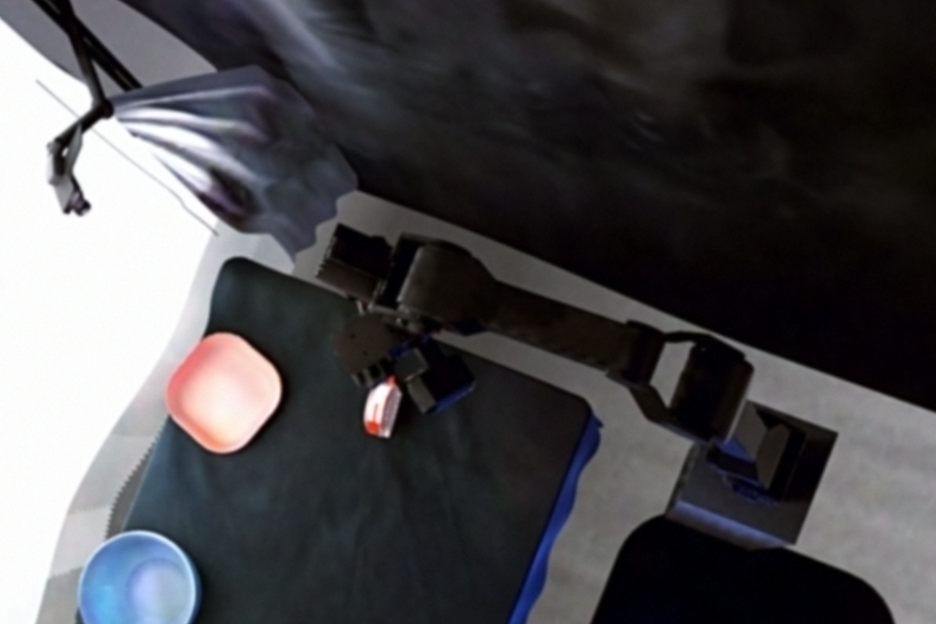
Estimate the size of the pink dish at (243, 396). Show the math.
True size ≈ 13.3 cm
Opposite edges: (189, 433), (256, 352)
Apparent size = sqrt((256 - 189)^2 + (433 - 352)^2) = 105 px
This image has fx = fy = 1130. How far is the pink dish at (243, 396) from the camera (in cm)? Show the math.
Distance = focal length * true size / apparent size = 1130 * 13.3 / 105 = 143.1 cm
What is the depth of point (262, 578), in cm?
140.2
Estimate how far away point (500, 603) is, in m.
1.349
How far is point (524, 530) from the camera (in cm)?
135.3
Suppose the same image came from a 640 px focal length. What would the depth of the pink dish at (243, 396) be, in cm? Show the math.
Distance = focal length * true size / apparent size = 640 * 13.3 / 105 = 81.1 cm
